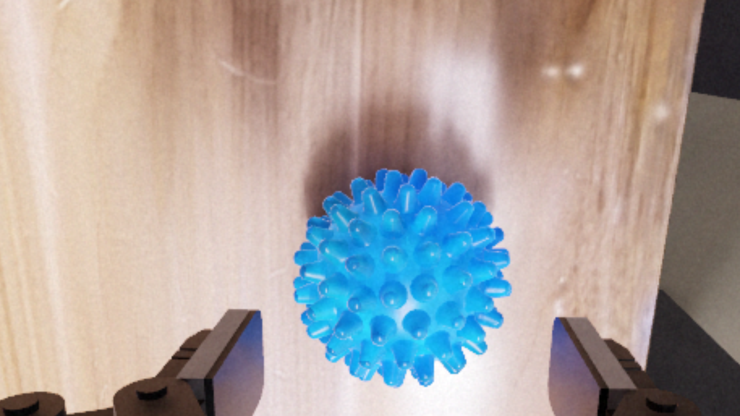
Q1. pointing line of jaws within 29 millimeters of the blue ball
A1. Yes.

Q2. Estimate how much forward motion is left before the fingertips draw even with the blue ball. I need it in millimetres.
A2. 28

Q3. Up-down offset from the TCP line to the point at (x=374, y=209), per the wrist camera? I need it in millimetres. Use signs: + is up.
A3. 25

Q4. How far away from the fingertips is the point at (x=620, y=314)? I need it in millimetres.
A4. 119

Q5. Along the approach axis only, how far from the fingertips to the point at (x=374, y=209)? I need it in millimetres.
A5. 40

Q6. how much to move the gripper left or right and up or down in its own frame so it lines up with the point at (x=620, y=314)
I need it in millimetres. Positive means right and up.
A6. (78, -25)

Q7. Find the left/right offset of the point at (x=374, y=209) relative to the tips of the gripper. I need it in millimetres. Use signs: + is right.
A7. -9

